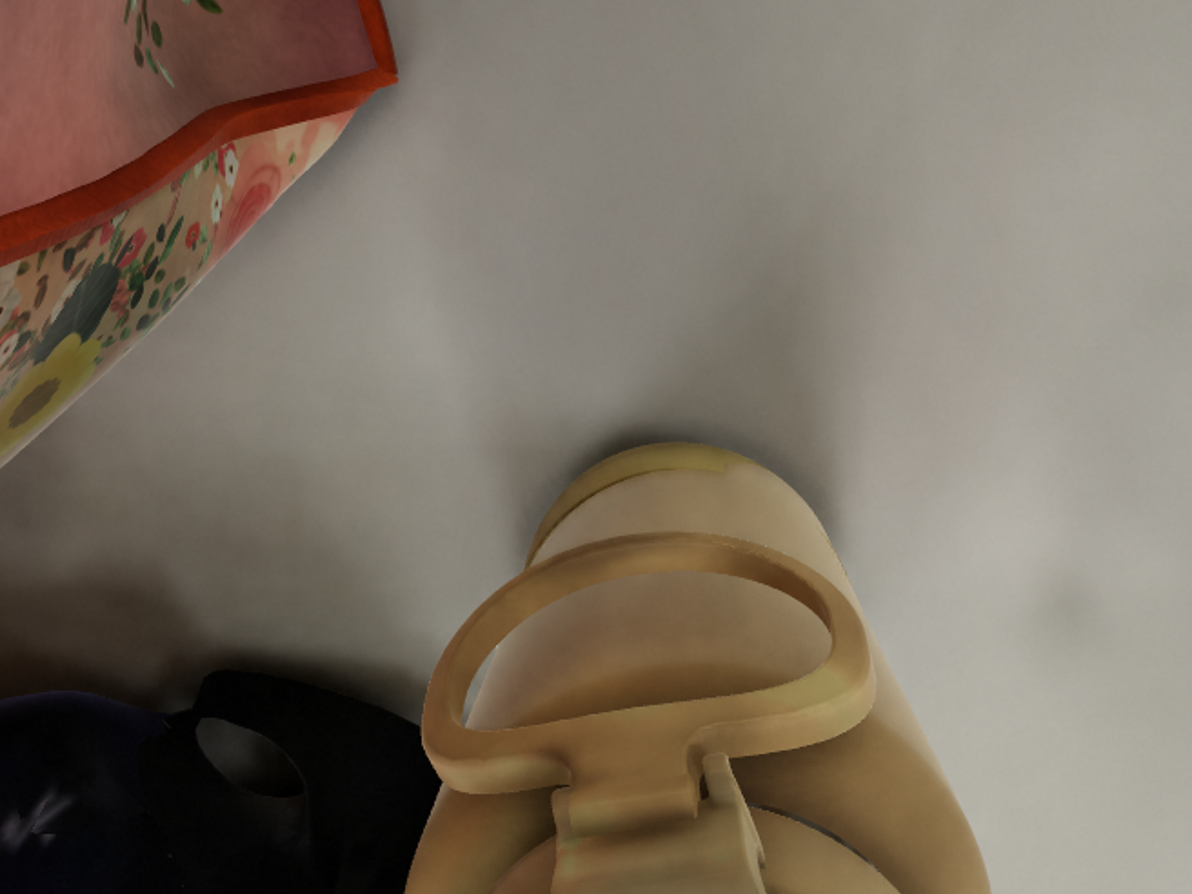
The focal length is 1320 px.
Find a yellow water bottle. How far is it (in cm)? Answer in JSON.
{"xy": [735, 854], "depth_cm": 14.9}
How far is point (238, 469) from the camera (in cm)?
38.5
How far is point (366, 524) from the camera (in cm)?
38.8
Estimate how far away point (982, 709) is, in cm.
39.7
